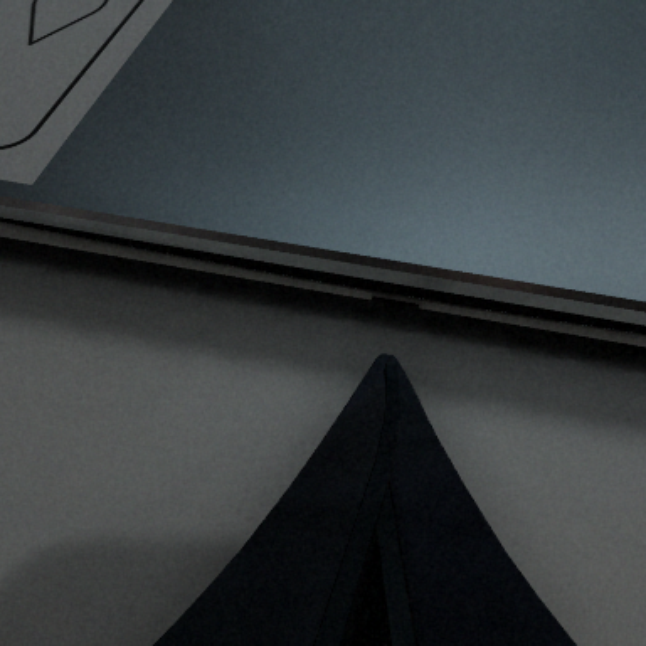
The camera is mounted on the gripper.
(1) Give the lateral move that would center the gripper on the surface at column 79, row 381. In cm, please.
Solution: Seen from the wrist camera, the surface at column 79, row 381 is offset from the fingertips by 5.7 cm left.
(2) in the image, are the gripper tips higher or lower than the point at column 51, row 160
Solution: The gripper tips are lower in the image.
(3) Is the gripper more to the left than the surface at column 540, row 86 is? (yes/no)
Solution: Yes
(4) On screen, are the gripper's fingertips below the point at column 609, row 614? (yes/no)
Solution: No.
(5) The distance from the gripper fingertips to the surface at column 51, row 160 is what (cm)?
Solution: From the fingertips, the distance to the surface at column 51, row 160 comes to 7.5 cm.
